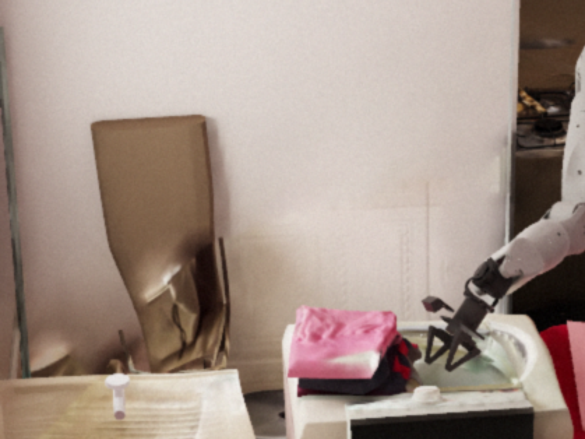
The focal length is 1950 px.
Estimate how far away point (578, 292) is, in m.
5.787
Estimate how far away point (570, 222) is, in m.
4.394
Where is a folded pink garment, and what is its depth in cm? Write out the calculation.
Pixel: (328, 350)
Edges: (292, 340), (389, 347)
Size in pixels = sqrt((389 - 292)^2 + (347 - 340)^2) = 97 px
True size ≈ 20.6 cm
Distance = focal length * true size / size in pixels = 1950 * 20.6 / 97 = 414.1 cm
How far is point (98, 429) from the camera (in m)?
4.423
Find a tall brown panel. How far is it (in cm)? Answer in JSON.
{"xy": [137, 155], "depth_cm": 495.2}
